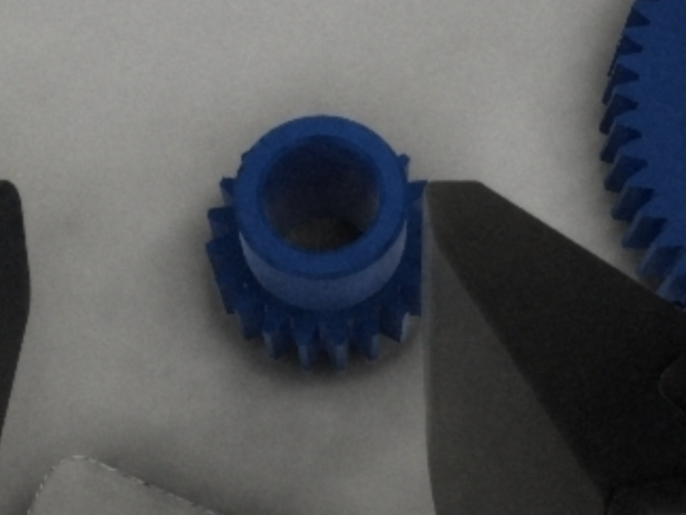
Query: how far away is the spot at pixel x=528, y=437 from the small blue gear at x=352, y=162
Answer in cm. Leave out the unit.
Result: 6.5
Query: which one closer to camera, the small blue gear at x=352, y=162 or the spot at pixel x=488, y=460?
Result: spot at pixel x=488, y=460
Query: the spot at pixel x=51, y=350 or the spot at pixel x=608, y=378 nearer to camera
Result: spot at pixel x=608, y=378
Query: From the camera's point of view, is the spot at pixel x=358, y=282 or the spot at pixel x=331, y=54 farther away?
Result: spot at pixel x=331, y=54
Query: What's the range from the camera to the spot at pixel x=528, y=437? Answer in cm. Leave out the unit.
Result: 6.4
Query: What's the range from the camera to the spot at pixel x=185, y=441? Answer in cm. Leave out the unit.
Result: 13.6
